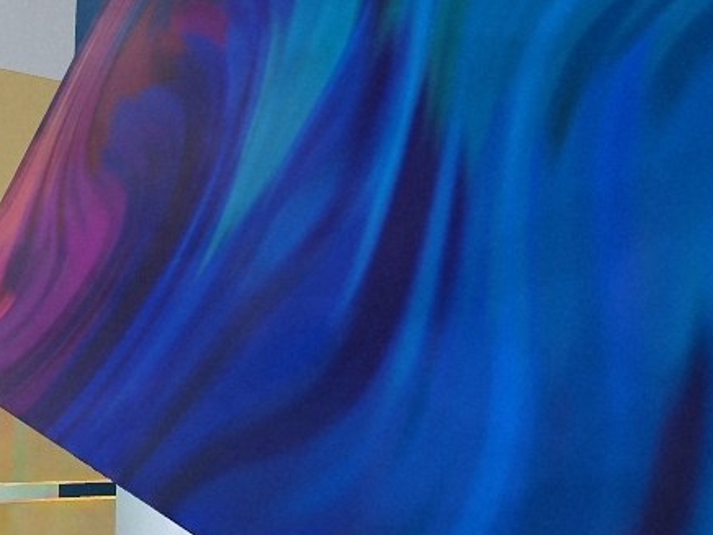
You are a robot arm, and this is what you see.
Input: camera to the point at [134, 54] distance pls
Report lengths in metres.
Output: 0.208 m
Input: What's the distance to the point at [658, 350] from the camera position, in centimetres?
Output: 7.5 cm
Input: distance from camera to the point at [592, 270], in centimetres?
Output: 8.4 cm
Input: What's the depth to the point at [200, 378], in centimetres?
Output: 12.7 cm
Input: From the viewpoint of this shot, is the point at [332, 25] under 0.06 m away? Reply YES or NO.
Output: NO
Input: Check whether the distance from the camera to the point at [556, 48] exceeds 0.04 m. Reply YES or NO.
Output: YES
